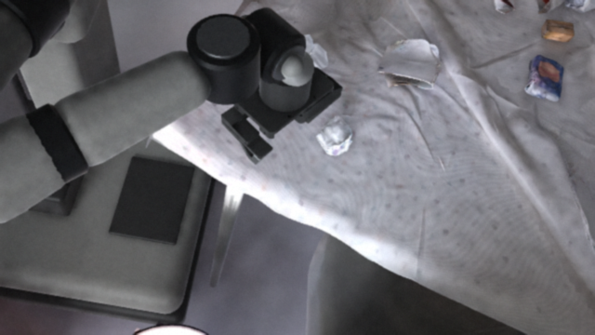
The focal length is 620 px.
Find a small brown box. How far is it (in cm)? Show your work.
Pixel: (552, 26)
Edges: (541, 28), (574, 33)
Size in pixels = √((574 - 541)² + (33 - 28)²) = 33 px
Actual size ≈ 5.4 cm
Distance = focal length · actual size / size in pixels = 620 · 5.4 / 33 = 101.5 cm
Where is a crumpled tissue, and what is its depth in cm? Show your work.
Pixel: (336, 133)
Edges: (324, 123), (347, 150)
Size in pixels = √((347 - 324)² + (150 - 123)²) = 35 px
Actual size ≈ 5.1 cm
Distance = focal length · actual size / size in pixels = 620 · 5.1 / 35 = 90.3 cm
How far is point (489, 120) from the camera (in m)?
0.94
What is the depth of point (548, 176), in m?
0.90
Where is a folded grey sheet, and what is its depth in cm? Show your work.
Pixel: (409, 65)
Edges: (380, 62), (441, 65)
Size in pixels = √((441 - 380)² + (65 - 62)²) = 61 px
Actual size ≈ 9.6 cm
Distance = focal length · actual size / size in pixels = 620 · 9.6 / 61 = 97.6 cm
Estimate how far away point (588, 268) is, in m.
0.83
